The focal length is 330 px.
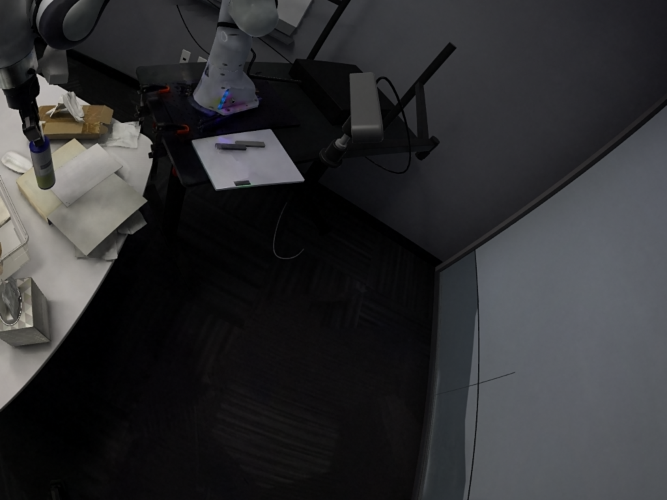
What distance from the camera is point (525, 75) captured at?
1310mm

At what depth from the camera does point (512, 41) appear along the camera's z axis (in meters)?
1.208

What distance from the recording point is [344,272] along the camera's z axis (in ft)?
6.763

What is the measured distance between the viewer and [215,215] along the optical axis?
179.6cm

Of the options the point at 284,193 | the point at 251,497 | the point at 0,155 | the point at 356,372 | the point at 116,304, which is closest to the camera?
the point at 0,155

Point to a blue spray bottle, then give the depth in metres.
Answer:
[43,182], 0.553 metres

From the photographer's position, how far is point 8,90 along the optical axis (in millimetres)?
319

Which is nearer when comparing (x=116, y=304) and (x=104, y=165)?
(x=104, y=165)

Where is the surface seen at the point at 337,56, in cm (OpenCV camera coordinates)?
(2.2, -101.1, 152.4)

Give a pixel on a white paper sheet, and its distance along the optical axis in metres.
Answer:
(88, 170), 0.755 metres

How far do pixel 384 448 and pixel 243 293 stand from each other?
3.764ft

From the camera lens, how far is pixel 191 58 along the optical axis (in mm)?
1673

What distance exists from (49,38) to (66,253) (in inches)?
22.51

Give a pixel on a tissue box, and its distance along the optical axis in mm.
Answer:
(30, 318), 463 mm

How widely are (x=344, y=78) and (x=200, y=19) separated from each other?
986 millimetres

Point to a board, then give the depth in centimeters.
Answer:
(267, 154), 98.0 centimeters

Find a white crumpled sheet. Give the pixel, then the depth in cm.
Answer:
[77,112], 76.6 cm

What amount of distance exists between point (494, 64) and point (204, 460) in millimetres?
2285

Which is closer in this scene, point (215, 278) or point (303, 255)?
point (215, 278)

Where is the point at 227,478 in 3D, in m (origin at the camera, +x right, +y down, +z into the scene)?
(-0.464, 1.000, 1.159)

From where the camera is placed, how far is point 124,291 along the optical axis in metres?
1.338

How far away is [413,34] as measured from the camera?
1338 mm
